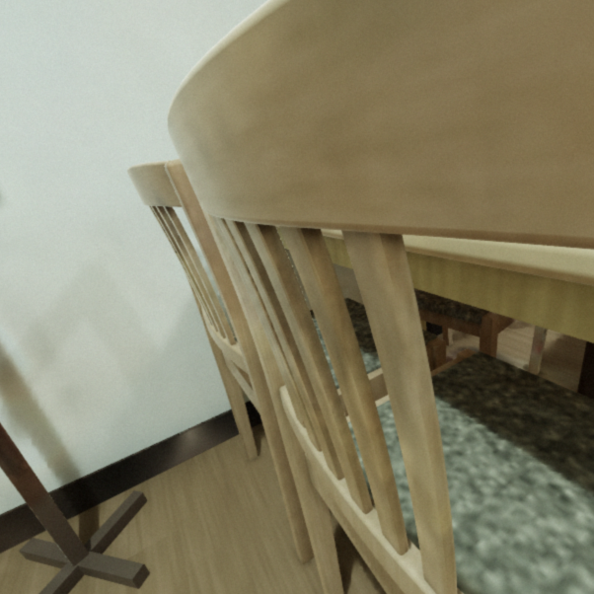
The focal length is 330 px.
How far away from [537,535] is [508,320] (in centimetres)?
70.0

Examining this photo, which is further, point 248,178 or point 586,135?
point 248,178

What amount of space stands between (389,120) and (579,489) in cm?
51.9

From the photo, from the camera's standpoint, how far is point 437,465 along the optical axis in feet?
0.478

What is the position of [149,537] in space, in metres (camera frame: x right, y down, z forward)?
(-0.367, 0.650, 0.933)

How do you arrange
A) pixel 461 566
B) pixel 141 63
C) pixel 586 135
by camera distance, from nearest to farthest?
pixel 586 135
pixel 461 566
pixel 141 63

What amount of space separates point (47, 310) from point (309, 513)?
2.621 feet

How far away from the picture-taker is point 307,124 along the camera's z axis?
10.1cm

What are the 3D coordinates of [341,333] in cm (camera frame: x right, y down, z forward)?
(2.6, 1.9, 16.2)

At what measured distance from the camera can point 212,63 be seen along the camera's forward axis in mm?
130

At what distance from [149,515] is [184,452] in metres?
0.199

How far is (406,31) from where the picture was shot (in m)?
0.066

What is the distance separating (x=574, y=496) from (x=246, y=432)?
901mm

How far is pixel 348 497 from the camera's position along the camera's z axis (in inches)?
11.57

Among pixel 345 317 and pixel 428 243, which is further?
pixel 428 243

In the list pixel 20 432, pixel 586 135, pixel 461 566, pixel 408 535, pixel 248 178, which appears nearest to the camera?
pixel 586 135

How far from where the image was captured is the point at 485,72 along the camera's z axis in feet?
0.188

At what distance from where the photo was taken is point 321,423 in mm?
287

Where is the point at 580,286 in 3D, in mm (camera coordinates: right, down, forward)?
(257, -8, 257)

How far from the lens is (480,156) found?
0.209 feet

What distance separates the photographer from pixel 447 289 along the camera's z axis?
0.406 m

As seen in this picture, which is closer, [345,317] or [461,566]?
[345,317]

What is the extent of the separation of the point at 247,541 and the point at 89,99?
112.2 centimetres
